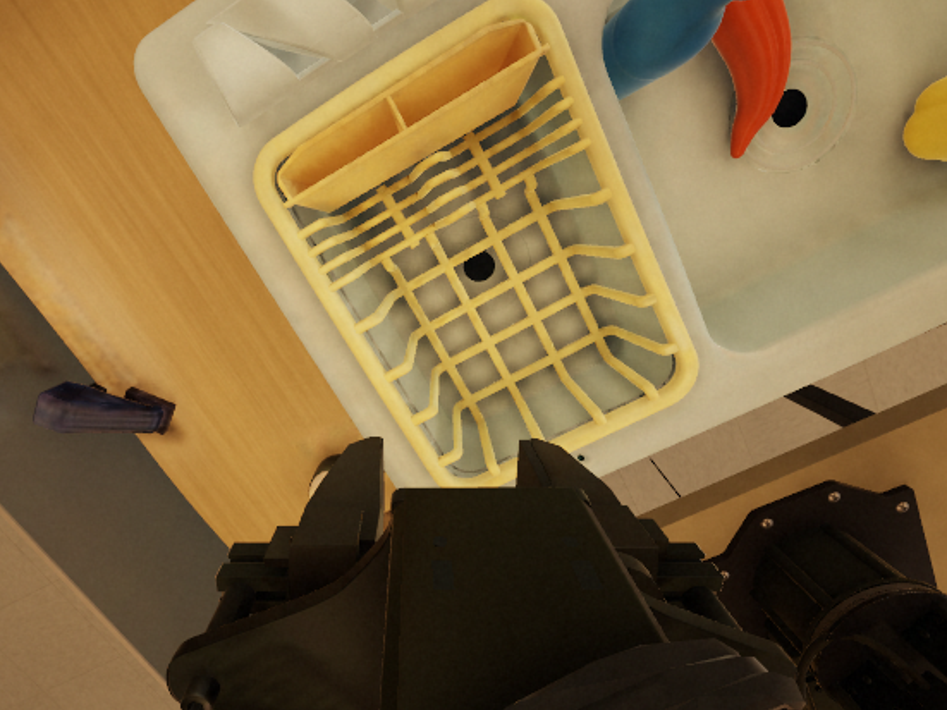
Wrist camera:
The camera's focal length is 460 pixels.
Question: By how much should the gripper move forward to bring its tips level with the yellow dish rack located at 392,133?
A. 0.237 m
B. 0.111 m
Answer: B.

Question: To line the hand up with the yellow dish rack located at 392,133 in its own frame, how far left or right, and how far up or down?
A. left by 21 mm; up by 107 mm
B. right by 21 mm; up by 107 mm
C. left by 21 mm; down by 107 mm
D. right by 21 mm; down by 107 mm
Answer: A.

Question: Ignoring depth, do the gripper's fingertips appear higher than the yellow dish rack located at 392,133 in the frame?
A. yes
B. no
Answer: B.

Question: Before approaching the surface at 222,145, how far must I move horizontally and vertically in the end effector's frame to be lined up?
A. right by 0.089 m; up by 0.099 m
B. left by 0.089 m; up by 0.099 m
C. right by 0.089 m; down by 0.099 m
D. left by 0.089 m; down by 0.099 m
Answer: B.

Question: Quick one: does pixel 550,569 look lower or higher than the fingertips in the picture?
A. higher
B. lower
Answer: B.

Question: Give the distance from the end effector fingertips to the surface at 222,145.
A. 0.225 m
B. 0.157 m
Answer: B.

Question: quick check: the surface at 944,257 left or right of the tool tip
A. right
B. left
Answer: A.

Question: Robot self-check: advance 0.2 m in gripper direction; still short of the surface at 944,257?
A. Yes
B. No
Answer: B.

